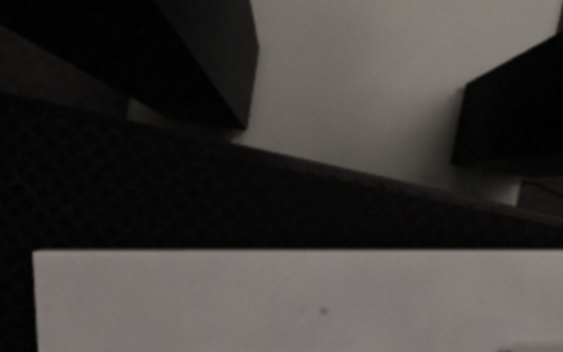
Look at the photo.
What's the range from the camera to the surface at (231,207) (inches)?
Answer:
It's 8.6 in away.
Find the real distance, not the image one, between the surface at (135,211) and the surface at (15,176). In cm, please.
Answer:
About 5.9 cm, straight-line.
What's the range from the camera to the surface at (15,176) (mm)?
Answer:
218 mm.
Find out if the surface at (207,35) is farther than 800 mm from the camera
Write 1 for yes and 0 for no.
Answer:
0
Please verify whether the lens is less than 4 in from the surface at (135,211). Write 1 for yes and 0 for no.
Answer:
0
